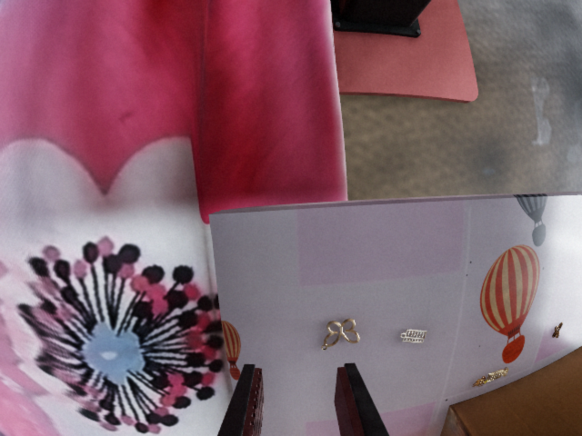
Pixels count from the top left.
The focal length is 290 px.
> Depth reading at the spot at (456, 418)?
14.6 cm
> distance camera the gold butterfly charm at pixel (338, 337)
14.9 cm
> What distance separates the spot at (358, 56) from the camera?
49.8 cm
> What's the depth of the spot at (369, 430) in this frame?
6.8 cm
